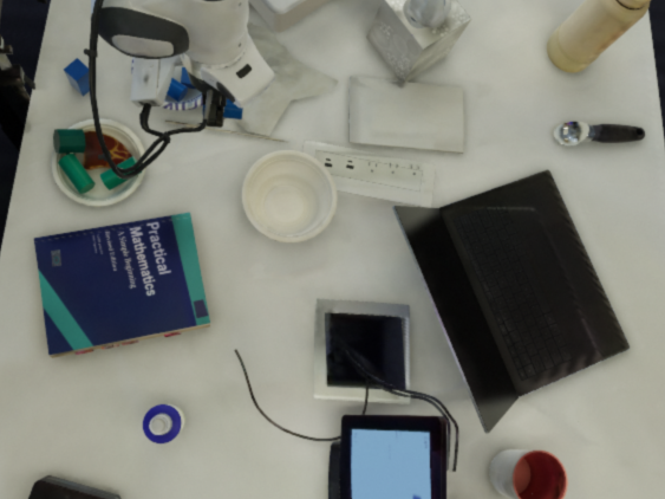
Looking through the camera, the beige water bottle at x=594, y=23 is about 117.5 centimeters away.
The depth at the silver tissue box at x=428, y=28 is 113.8 centimeters.
The estimated distance from the silver tissue box at x=428, y=28 to pixel x=417, y=274 is 41.0 centimeters.
The white empty bowl at x=273, y=200 appears at a camera distance of 116.1 centimeters.
The segment joining the laptop at x=516, y=319 and the blue book at x=145, y=278 has a length of 61.6 centimeters.
